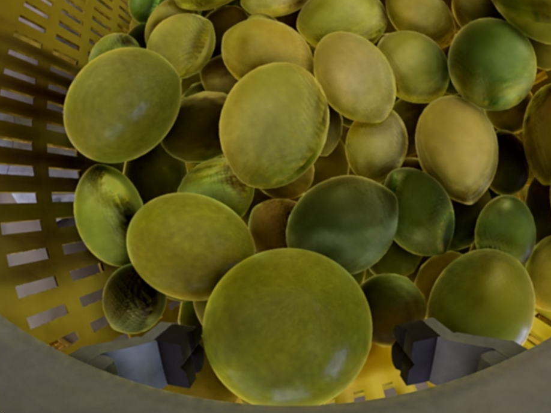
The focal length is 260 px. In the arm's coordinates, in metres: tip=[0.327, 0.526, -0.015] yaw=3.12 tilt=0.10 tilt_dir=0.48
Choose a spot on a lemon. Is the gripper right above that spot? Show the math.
Lemon: at (451, 152)
Where the gripper would land: (304, 306)
Error right in the picture ~ 0.072 m
Error up in the picture ~ 0.073 m
Picture right, in the arm's axes = (cos(yaw), sin(yaw)) = (cos(3.12), sin(3.12)) = (-1.000, 0.022)
Picture up, in the arm's axes = (-sin(yaw), cos(yaw)) = (-0.022, -1.000)
Move = error right * picture right + error up * picture up = 0.072 * (-1.000, 0.022) + 0.073 * (-0.022, -1.000) = (-0.074, -0.071) m
Target = tip + move = (0.327, 0.526) + (-0.074, -0.071) = (0.253, 0.455) m
Length of the move = sqrt((-0.074)**2 + (-0.071)**2) = 0.103 m
Lined up (within 0.02 m)? 0.103 >= 0.02, so no
